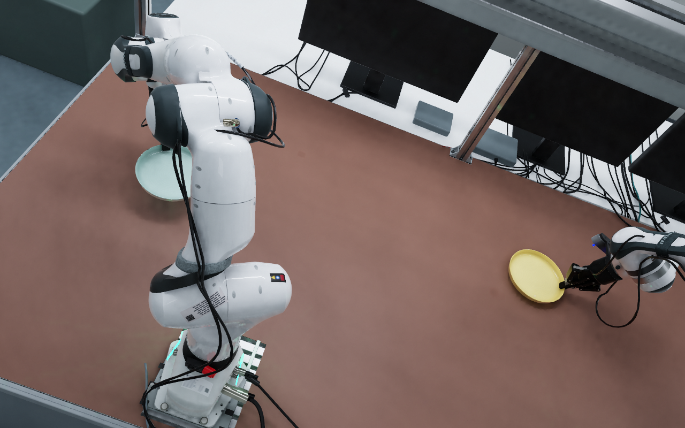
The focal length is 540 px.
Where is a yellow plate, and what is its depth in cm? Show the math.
Position in the image: (541, 276)
Opposite edges: (513, 254), (558, 299)
Apparent span = √((558 - 513)² + (299 - 254)²) = 64 px
Actual span ≈ 18.4 cm
Depth = focal length × actual span / apparent span = 540 × 18.4 / 64 = 155.2 cm
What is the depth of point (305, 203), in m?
1.616
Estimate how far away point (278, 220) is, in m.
1.554
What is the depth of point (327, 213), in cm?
161.7
